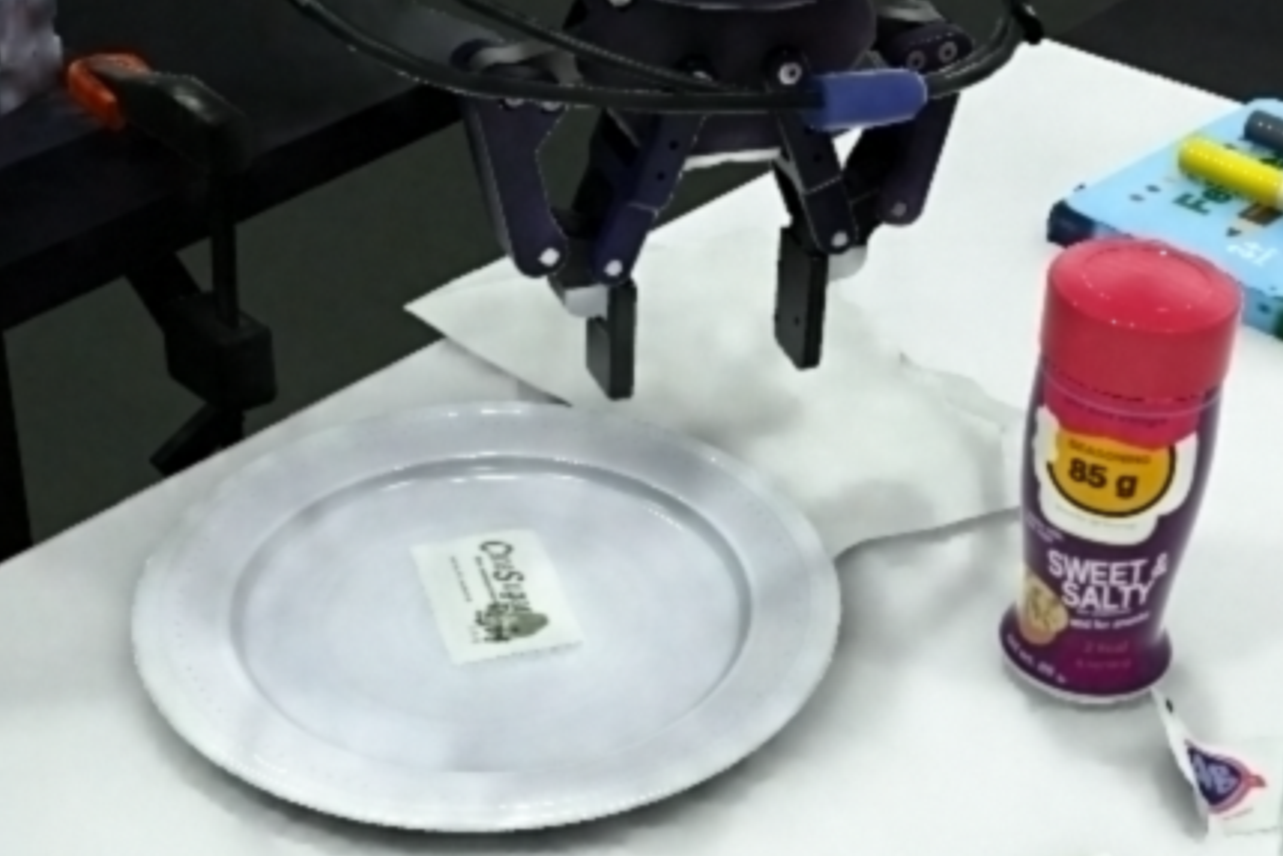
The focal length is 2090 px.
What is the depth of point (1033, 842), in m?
0.52
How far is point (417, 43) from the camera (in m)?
0.91
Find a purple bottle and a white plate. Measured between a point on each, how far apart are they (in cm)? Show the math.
Purple bottle: pixel (1108, 639), depth ≈ 55.7 cm
White plate: pixel (375, 716), depth ≈ 53.8 cm
Offset in the image plane ≈ 19.2 cm
Depth offset = 55.7 − 53.8 = 1.9 cm
Straight-line distance = √(offset in the image plane² + depth offset²) = √(19.2² + 1.9²) = 19.3 cm
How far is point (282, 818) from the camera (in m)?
0.51
